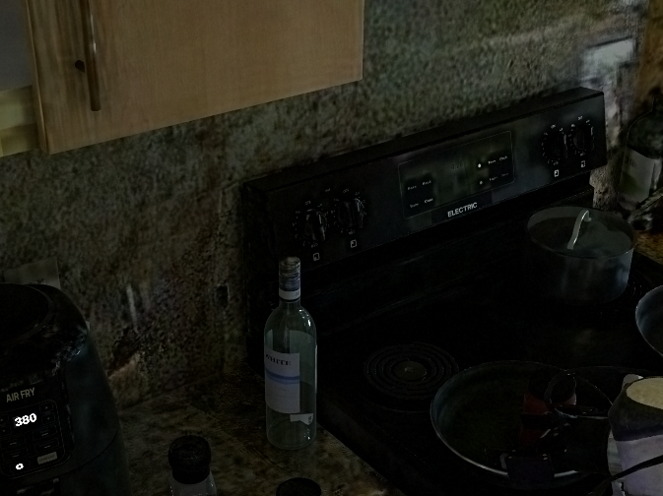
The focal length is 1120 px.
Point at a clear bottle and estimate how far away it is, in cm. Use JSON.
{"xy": [281, 351], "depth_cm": 158.5}
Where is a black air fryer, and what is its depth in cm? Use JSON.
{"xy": [13, 382], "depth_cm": 126.9}
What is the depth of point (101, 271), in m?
1.60
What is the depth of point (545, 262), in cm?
194.5
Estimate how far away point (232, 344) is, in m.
1.83
